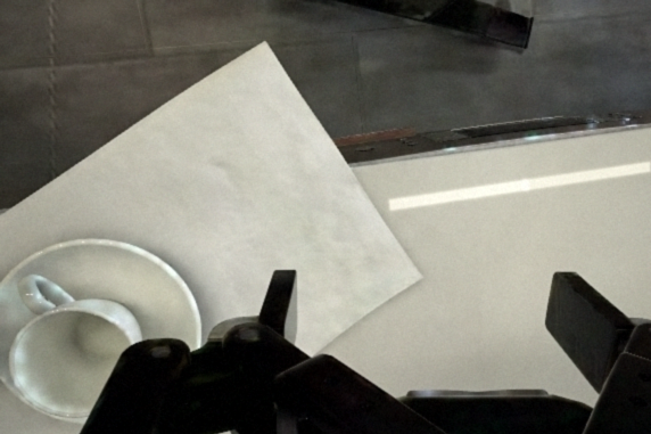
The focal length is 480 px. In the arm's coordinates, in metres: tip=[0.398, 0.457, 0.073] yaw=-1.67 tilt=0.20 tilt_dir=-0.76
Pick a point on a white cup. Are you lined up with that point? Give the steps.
White cup: pixel (81, 340)
Going straight down, the gripper lands at: (350, 214)
Error right in the picture ≈ -0.168 m
Error up in the picture ≈ -0.075 m
Picture right, in the arm's axes = (cos(yaw), sin(yaw)) = (cos(-1.67), sin(-1.67)) = (-0.099, -0.995)
Picture up, in the arm's axes = (-sin(yaw), cos(yaw)) = (0.995, -0.099)
Move = error right × picture right + error up × picture up = -0.168 × (-0.099, -0.995) + (-0.075) × (0.995, -0.099) = (-0.058, 0.175) m
Goal = tip + move = (0.398, 0.457) + (-0.058, 0.175) = (0.340, 0.632) m
Distance to move = √((-0.058)² + 0.175²) = 0.184 m
Lined up (within 0.02 m)? 0.184 ≥ 0.02, so no
